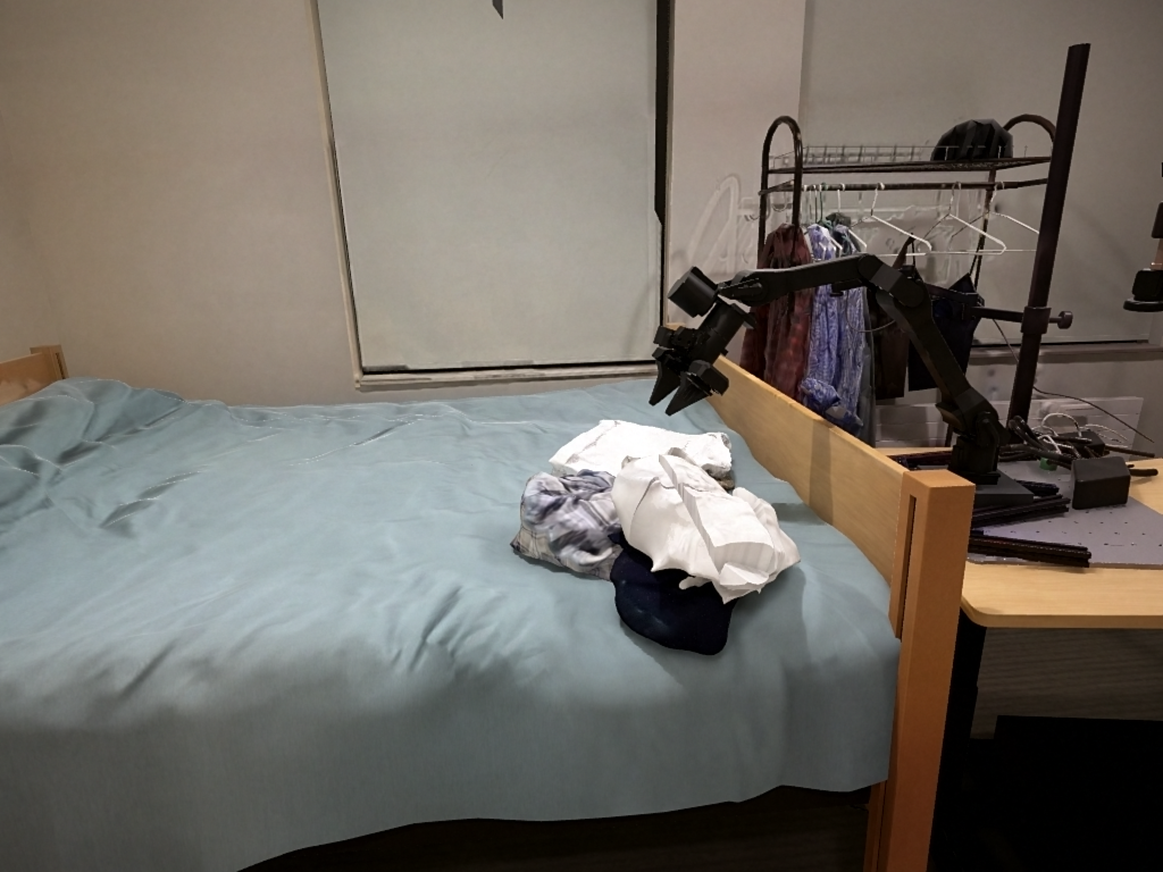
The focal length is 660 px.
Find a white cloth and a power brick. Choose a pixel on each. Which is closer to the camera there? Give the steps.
White cloth: pixel (646, 504), depth ≈ 92.6 cm
Power brick: pixel (1094, 478), depth ≈ 116.5 cm
Comparison: 92.6 < 116.5
Answer: white cloth
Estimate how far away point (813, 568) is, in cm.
101.2
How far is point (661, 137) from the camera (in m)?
2.567
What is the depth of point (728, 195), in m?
2.546
